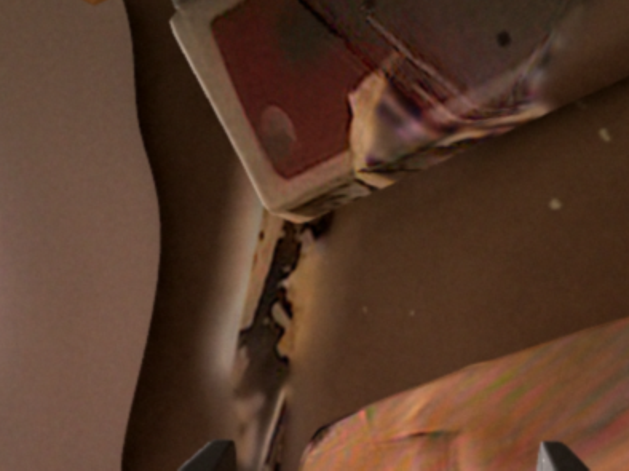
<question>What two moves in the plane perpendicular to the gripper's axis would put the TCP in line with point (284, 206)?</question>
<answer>Move 2.2 inches to the left and 3.0 inches down.</answer>
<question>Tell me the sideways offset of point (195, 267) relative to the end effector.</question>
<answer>Maybe 4.4 inches to the left.</answer>
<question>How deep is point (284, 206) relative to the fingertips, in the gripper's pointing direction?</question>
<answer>Approximately 9.5 inches.</answer>
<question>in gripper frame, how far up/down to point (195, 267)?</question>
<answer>It's 5.2 inches down in the gripper's frame.</answer>
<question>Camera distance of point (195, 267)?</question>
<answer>The camera is 16.8 inches from point (195, 267).</answer>
